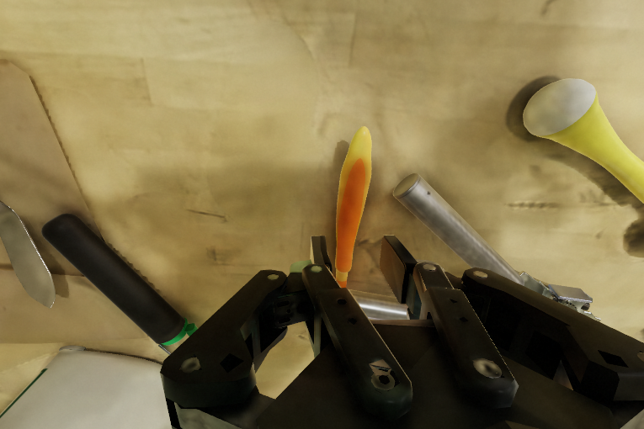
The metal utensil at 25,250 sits 20.8cm from the gripper's fingertips.
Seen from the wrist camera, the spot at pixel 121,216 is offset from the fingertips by 14.6cm left.
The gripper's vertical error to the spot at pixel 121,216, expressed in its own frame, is 1.2cm up.
